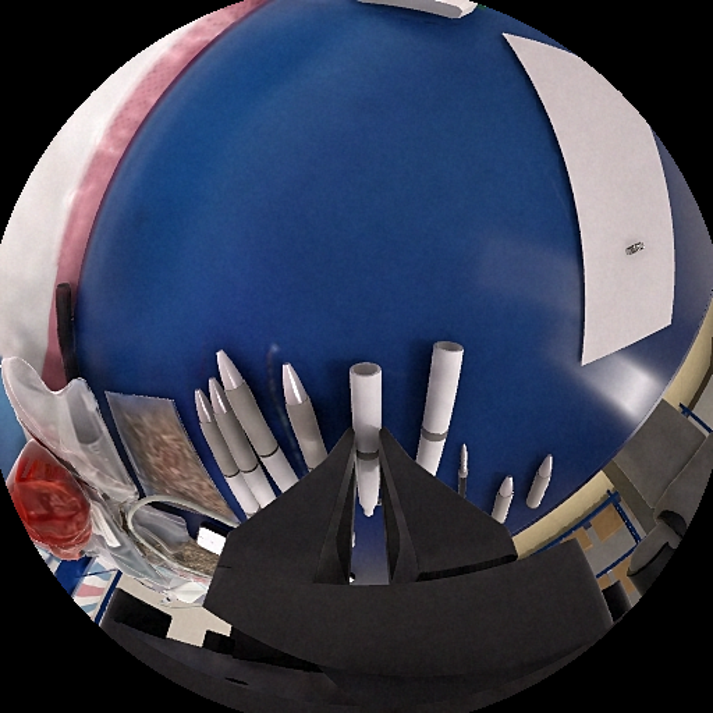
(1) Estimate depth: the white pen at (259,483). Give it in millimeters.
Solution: 121mm
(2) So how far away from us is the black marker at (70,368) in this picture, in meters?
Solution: 0.100m
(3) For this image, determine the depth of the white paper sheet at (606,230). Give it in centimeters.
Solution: 6.9cm
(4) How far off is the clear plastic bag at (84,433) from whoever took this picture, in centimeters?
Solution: 8.7cm
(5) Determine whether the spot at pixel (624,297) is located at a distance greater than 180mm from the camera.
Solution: no
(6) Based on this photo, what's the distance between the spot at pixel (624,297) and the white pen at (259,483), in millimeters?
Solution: 223mm
